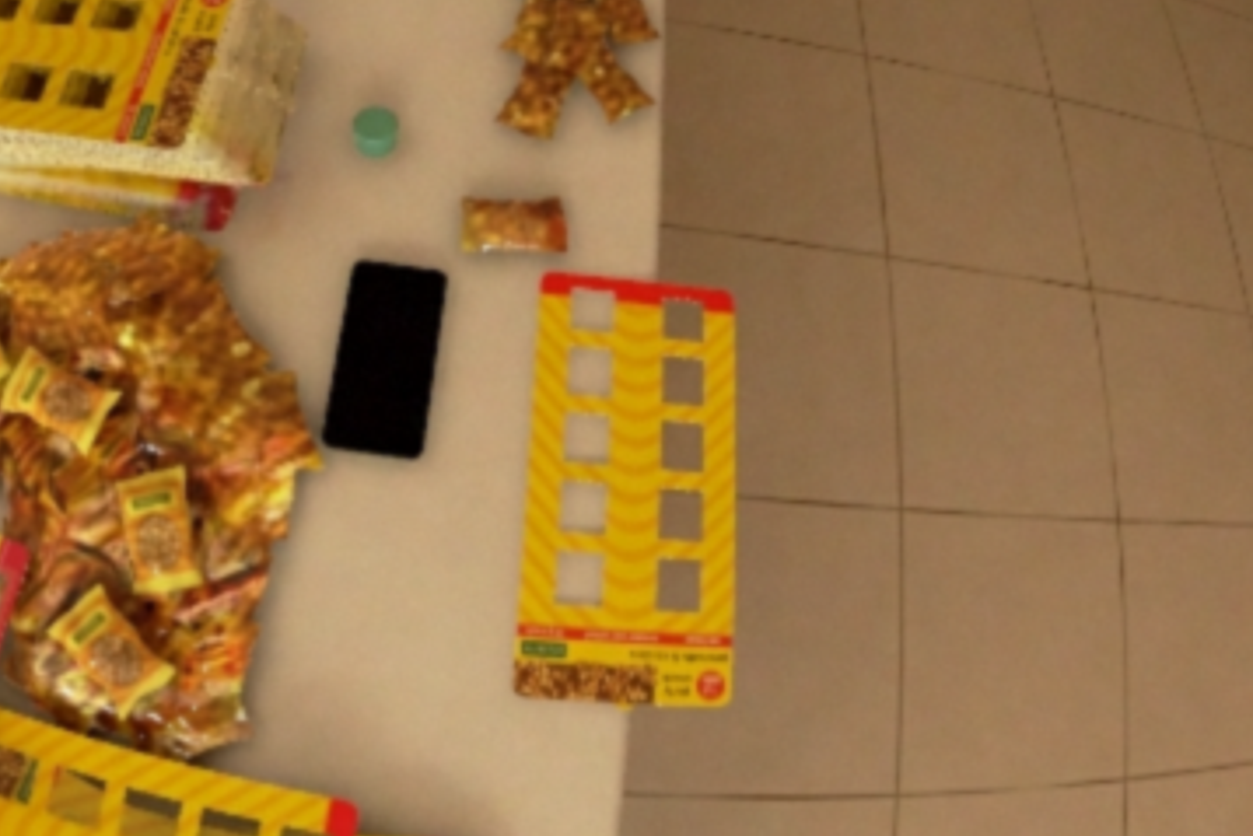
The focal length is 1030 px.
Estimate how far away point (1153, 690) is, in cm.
143.6
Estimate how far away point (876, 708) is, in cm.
140.7
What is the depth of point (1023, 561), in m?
1.522
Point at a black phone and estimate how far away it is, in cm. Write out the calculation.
Location: (383, 376)
Edge pixels: (336, 352), (437, 366)
Size in the image = √((437 − 336)² + (366 − 352)²) = 102 px
Real size ≈ 7.7 cm
Distance from the camera = focal length × real size ÷ size in the image = 1030 × 7.7 ÷ 102 = 77.8 cm
